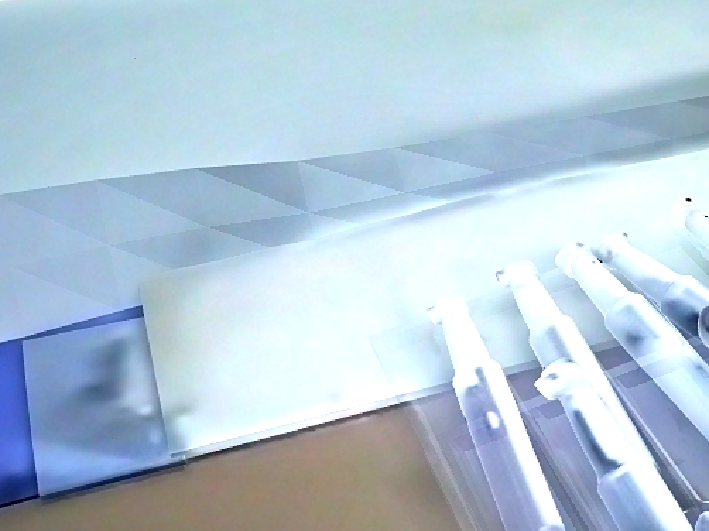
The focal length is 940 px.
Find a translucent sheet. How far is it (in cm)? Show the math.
Pixel: (84, 417)
Edges: (29, 421), (158, 389)
Size in the image = sqrt((158 - 29)^2 + (421 - 389)^2) = 133 px
Actual size ≈ 8.4 cm
Distance from the camera = focal length * actual size / size in the image = 940 * 8.4 / 133 = 59.4 cm
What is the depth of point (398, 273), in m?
0.703
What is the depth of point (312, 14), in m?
1.001
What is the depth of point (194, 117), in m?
0.816
